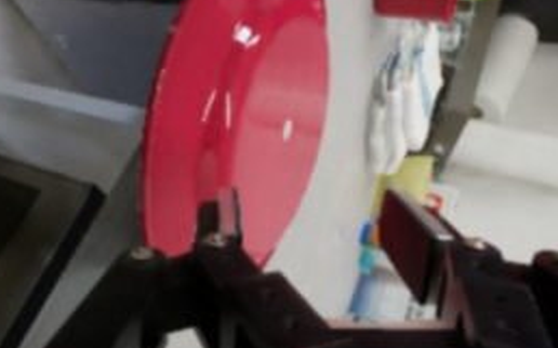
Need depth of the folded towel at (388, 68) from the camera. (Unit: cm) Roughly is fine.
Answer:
68 cm
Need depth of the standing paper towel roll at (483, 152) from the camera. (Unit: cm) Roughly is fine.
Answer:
102 cm
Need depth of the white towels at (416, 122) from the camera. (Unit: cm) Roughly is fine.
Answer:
70 cm
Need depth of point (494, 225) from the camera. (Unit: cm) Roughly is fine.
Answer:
106 cm
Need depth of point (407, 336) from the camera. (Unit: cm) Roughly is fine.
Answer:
10 cm
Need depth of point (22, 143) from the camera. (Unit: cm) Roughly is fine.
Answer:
54 cm
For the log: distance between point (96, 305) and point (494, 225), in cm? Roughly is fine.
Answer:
107 cm
